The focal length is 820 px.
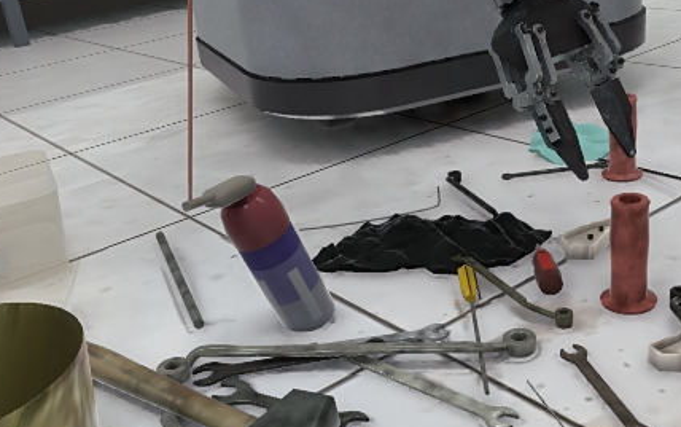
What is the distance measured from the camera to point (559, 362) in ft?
1.847

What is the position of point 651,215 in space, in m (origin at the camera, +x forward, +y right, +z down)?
(0.761, 0.295, 0.002)

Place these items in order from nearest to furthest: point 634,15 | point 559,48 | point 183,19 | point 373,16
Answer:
point 559,48 < point 373,16 < point 634,15 < point 183,19

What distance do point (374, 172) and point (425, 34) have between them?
17.4cm

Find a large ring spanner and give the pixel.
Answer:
(522, 348)

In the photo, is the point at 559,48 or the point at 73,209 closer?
the point at 559,48

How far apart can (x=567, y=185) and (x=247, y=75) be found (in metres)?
0.434

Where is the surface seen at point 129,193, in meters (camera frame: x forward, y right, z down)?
(1.018, -0.257, -0.024)

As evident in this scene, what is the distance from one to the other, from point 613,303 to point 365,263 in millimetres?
224

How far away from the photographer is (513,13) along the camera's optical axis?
0.583 meters

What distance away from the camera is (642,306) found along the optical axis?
605 millimetres

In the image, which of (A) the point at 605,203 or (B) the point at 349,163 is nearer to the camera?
(A) the point at 605,203

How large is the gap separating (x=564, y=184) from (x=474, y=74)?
21.3 centimetres

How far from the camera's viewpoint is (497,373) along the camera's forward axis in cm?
56.1

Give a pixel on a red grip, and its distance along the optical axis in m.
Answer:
[624, 250], 0.593 m

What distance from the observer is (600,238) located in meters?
0.700

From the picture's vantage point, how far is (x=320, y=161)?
103.5cm

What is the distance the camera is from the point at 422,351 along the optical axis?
1.880 feet

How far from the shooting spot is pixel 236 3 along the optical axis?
1026 mm
